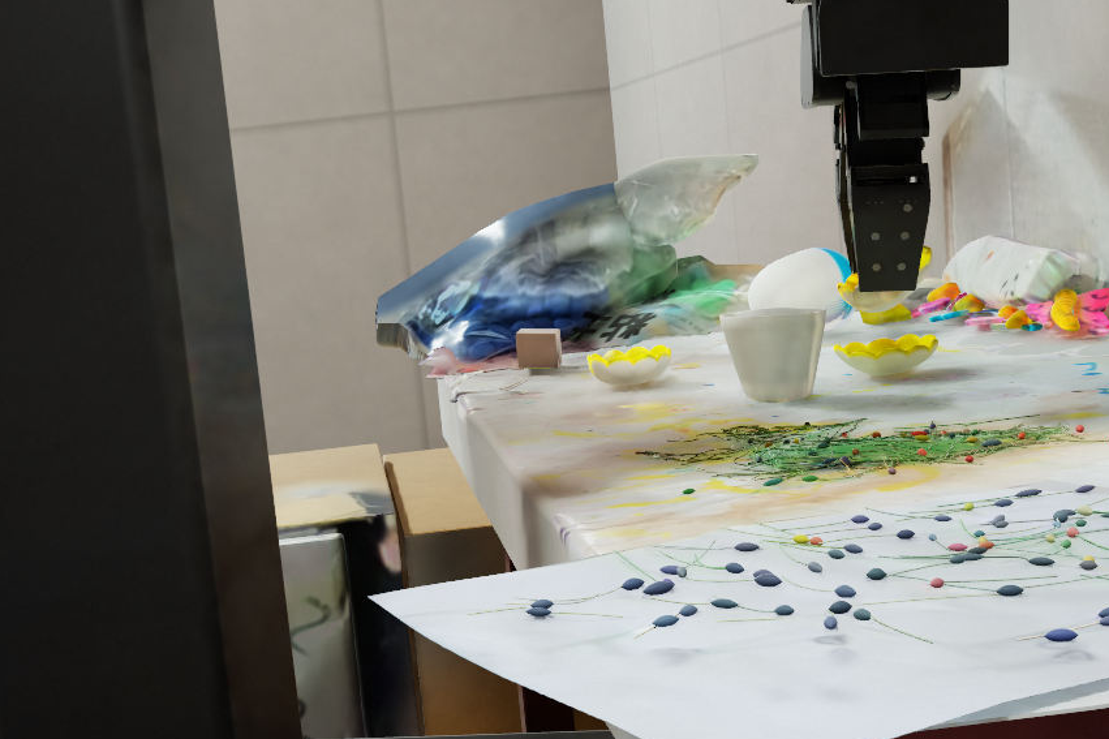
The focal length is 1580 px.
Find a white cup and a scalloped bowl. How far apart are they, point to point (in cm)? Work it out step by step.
White cup: at (759, 352), depth ≈ 91.2 cm
Scalloped bowl: at (637, 359), depth ≈ 102.1 cm
Gap across the image ≈ 5.0 cm
Depth gap = 102.1 − 91.2 = 10.9 cm
Distance = √(gap across the image² + depth gap²) = √(5.0² + 10.9²) = 12.0 cm
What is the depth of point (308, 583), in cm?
151.0
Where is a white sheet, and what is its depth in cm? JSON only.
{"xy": [657, 656], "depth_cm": 43.4}
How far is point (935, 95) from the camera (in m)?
0.812
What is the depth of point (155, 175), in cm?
84.4
